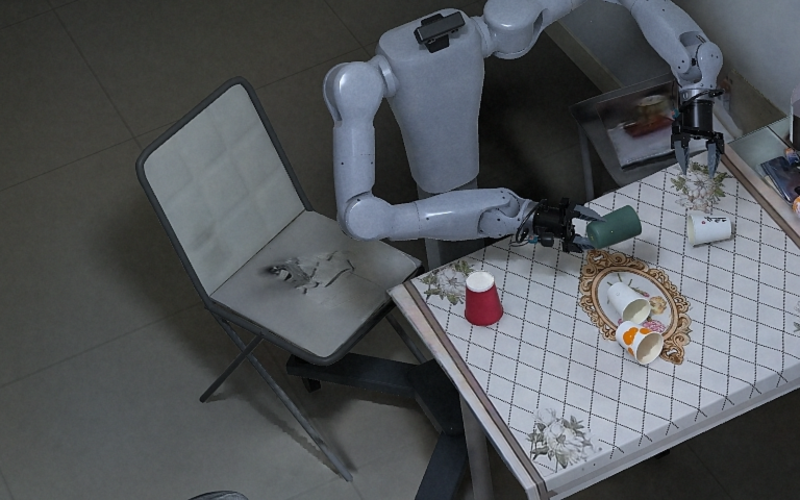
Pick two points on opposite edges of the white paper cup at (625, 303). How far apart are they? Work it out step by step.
Physical size ≈ 10.5 cm
Edge pixels: (608, 290), (645, 318)
Size in the image = sqrt((645 - 608)^2 + (318 - 290)^2) = 46 px
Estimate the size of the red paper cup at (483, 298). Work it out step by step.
Physical size ≈ 12.8 cm
Edge pixels: (483, 270), (483, 326)
Size in the image = 326 - 270 = 56 px
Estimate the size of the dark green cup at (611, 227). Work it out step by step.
Physical size ≈ 11.9 cm
Edge pixels: (588, 237), (639, 217)
Size in the image = sqrt((639 - 588)^2 + (237 - 217)^2) = 55 px
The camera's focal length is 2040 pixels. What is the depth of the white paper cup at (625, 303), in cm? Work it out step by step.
Depth = focal length * physical size / size in the image = 2040 * 10.5 / 46 = 465.7 cm
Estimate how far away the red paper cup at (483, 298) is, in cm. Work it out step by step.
Depth = focal length * physical size / size in the image = 2040 * 12.8 / 56 = 466.3 cm
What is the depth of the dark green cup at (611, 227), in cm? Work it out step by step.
Depth = focal length * physical size / size in the image = 2040 * 11.9 / 55 = 441.4 cm
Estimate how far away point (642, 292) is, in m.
4.62
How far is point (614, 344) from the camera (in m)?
4.52
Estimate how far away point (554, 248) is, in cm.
475.8
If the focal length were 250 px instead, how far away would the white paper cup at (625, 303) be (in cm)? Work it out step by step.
Depth = focal length * physical size / size in the image = 250 * 10.5 / 46 = 57.1 cm
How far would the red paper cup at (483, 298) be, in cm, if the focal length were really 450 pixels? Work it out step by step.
Depth = focal length * physical size / size in the image = 450 * 12.8 / 56 = 102.9 cm
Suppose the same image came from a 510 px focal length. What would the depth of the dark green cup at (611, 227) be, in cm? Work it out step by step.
Depth = focal length * physical size / size in the image = 510 * 11.9 / 55 = 110.3 cm
